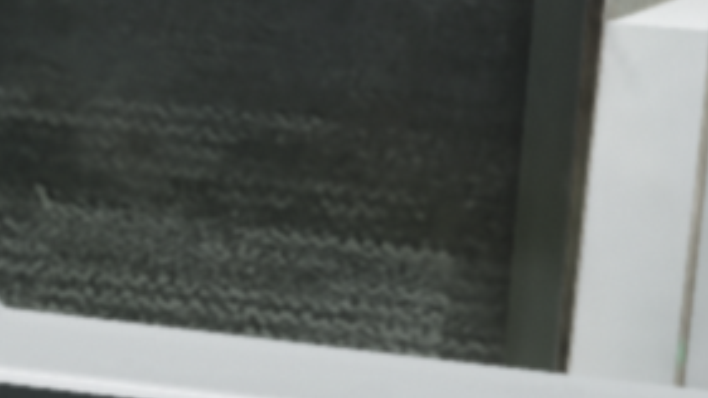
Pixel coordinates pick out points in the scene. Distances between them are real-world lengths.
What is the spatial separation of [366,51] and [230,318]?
19.0 cm

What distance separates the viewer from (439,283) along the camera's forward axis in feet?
3.73

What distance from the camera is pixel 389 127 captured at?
44.54 inches

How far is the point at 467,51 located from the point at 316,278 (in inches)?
6.72

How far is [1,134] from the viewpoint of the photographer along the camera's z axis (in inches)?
45.17

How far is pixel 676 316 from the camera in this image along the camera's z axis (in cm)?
64.0

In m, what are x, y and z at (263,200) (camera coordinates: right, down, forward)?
(-0.057, 0.001, 1.140)

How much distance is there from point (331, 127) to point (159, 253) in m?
0.14

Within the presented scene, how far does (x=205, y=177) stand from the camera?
3.743 ft

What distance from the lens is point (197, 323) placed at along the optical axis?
45.19 inches

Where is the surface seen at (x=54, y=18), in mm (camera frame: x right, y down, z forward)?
(-191, -115, 1140)

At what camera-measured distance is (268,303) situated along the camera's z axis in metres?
1.14

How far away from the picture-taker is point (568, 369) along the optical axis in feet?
2.13

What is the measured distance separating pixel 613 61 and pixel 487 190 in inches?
19.51

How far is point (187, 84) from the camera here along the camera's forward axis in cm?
113.7

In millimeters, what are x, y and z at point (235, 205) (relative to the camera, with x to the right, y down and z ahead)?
(-75, 4, 1141)
